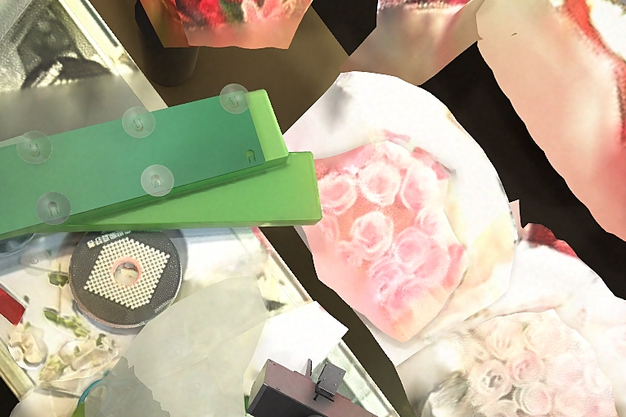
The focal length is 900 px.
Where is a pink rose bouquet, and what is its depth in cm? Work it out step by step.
Position in the image: (378, 233)
Opposite edges: (310, 107), (481, 309)
Span in pixels = √((481 - 310)² + (309 - 107)²) = 265 px
Real span ≈ 44.1 cm
Depth = focal length · real span / span in pixels = 900 · 44.1 / 265 = 149.8 cm
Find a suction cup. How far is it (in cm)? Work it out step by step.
Position in the image: (37, 144)
Opposite edges: (16, 147), (52, 147)
Span in pixels = 52 - 16 = 36 px
Real span ≈ 4.3 cm
Depth = focal length · real span / span in pixels = 900 · 4.3 / 36 = 107.5 cm
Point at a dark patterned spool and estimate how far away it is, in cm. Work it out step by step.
Position in the image: (113, 271)
Opposite edges: (68, 281), (181, 277)
Span in pixels = √((181 - 68)² + (281 - 277)²) = 113 px
Real span ≈ 15.2 cm
Depth = focal length · real span / span in pixels = 900 · 15.2 / 113 = 121.1 cm
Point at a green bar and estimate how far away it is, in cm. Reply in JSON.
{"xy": [212, 206], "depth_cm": 125.7}
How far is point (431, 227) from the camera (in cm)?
148.7
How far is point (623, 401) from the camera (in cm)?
153.6
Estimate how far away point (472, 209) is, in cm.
149.1
